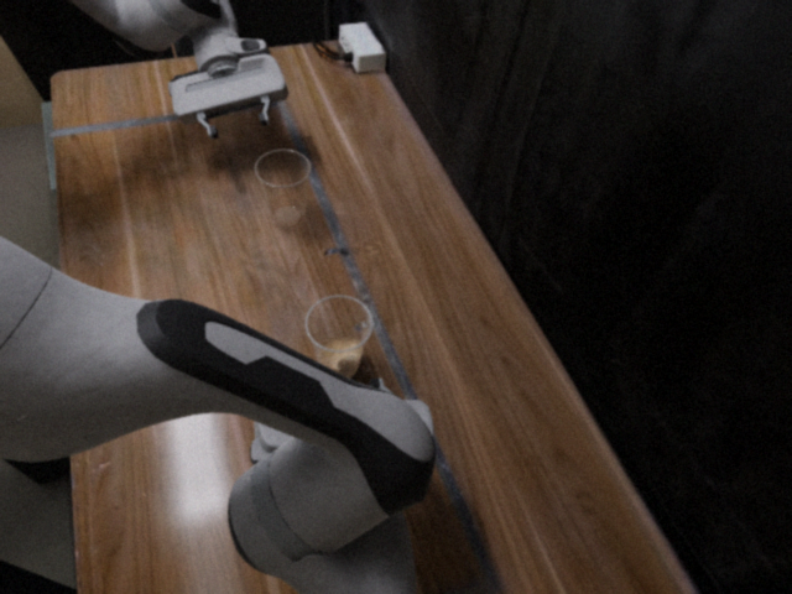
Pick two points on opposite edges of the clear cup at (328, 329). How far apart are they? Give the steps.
Actual size ≈ 9.0 cm
Opposite edges: (305, 320), (364, 343)
Apparent size = √((364 − 305)² + (343 − 320)²) = 63 px
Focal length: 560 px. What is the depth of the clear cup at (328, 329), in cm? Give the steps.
Distance = focal length × actual size / apparent size = 560 × 9.0 / 63 = 80.0 cm
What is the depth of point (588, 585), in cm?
72.3
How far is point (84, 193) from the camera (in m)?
1.033
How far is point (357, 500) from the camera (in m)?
0.406
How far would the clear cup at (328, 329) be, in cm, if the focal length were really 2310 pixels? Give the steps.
Distance = focal length × actual size / apparent size = 2310 × 9.0 / 63 = 330.0 cm
